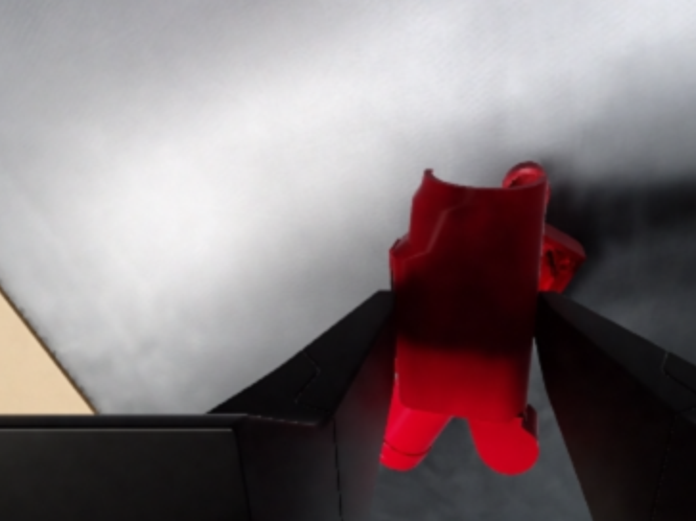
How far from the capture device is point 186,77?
0.180 m

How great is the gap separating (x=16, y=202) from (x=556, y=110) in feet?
0.750

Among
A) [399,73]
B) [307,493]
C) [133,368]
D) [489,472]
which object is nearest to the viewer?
[307,493]

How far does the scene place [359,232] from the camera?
182 millimetres

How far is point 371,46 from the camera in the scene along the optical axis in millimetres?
153

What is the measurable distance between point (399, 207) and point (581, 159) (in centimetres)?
6.4

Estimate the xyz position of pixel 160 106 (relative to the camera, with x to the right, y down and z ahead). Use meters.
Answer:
(-0.068, -0.058, 0.189)

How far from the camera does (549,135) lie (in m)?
0.144

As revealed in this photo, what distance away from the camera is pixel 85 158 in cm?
21.1

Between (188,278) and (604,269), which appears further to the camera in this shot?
(188,278)

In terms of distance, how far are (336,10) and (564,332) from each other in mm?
124

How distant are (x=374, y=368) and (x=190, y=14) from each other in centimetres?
14.8

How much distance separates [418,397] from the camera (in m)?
0.114

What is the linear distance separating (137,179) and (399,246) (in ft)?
0.467

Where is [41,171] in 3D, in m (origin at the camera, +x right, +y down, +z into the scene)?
(-0.125, -0.039, 0.222)

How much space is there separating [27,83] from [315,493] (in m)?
0.214

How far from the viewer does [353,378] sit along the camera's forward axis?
69 mm

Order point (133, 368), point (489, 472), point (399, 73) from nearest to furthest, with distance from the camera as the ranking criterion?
point (399, 73) < point (489, 472) < point (133, 368)

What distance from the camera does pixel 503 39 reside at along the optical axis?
0.137 metres

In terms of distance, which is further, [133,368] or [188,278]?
[133,368]

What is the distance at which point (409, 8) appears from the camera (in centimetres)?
14.4

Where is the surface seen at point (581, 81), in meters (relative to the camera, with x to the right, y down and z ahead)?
(0.072, -0.055, 0.134)
